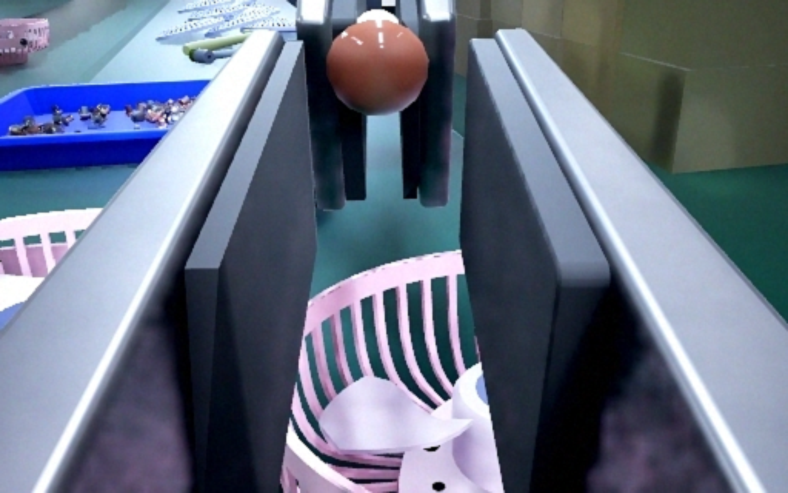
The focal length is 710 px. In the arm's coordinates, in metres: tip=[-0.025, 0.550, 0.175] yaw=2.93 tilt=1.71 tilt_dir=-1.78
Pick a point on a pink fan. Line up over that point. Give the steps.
Pink fan: pixel (397, 418)
Spot straight below the gripper: below the picture
Gap right in the picture ~ 0.001 m
Gap up in the picture ~ 0.098 m
Picture right, in the arm's axes = (cos(yaw), sin(yaw)) = (cos(2.93), sin(2.93)) = (-0.978, 0.210)
Picture up, in the arm's axes = (-sin(yaw), cos(yaw)) = (-0.210, -0.978)
Move = gap right * picture right + gap up * picture up = 0.001 * (-0.978, 0.210) + 0.098 * (-0.210, -0.978) = (-0.022, -0.096) m
Target = tip + move = (-0.025, 0.550) + (-0.022, -0.096) = (-0.047, 0.454) m
Distance to move = sqrt((-0.022)**2 + (-0.096)**2) = 0.098 m
Lined up before moving (within 0.02 m)? 0.098 >= 0.02, so no
